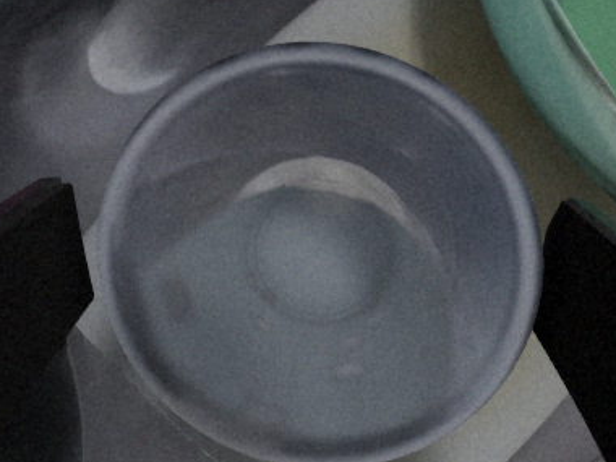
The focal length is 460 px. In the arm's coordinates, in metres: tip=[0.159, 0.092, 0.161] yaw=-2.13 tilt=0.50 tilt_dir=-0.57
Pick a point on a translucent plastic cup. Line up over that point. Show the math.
Translucent plastic cup: at (373, 325)
Where the gripper would land: (309, 259)
Gap right in the picture ≈ 0.020 m
Gap up in the picture ≈ -0.019 m
Picture right, in the arm's axes = (cos(yaw), sin(yaw)) = (cos(-2.13), sin(-2.13)) = (-0.531, -0.848)
Picture up, in the arm's axes = (-sin(yaw), cos(yaw)) = (0.848, -0.531)
Move = gap right × picture right + gap up × picture up = 0.020 × (-0.531, -0.848) + (-0.019) × (0.848, -0.531) = (-0.027, -0.007) m
Goal = tip + move = (0.159, 0.092) + (-0.027, -0.007) = (0.132, 0.085) m
Length of the move = √((-0.027)² + (-0.007)²) = 0.028 m
Lined up before moving (within 0.02 m)? 0.028 ≥ 0.02, so no
